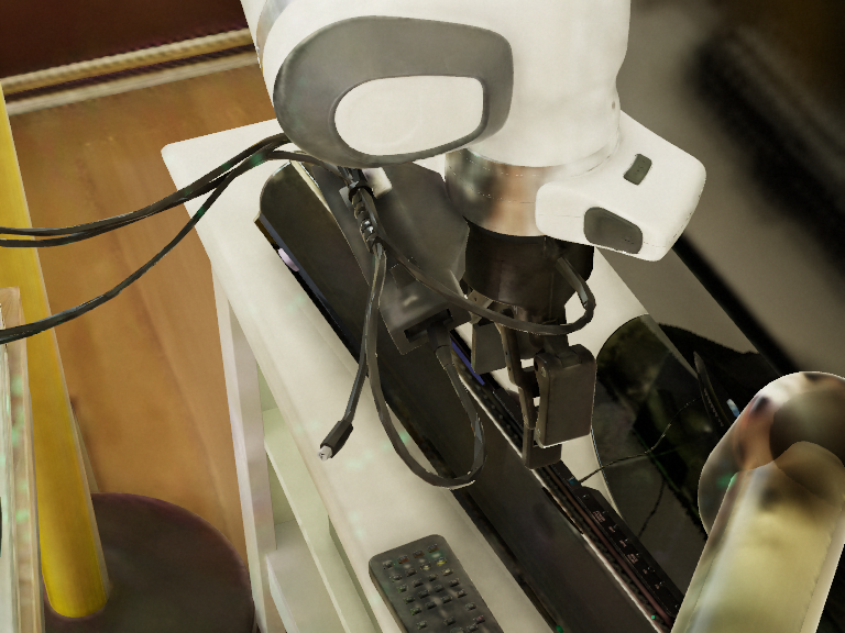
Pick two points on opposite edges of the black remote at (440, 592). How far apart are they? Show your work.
True size ≈ 5.7 cm
Edge pixels: (395, 621), (468, 575)
Apparent size = √((468 - 395)² + (621 - 575)²) = 86 px
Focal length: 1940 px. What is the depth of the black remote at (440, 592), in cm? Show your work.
Depth = focal length · true size / apparent size = 1940 · 5.7 / 86 = 128.6 cm
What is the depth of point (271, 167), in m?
1.600
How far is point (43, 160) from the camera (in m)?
2.627
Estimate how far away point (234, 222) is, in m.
1.548
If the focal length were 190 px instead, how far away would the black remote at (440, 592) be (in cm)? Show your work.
Depth = focal length · true size / apparent size = 190 · 5.7 / 86 = 12.6 cm
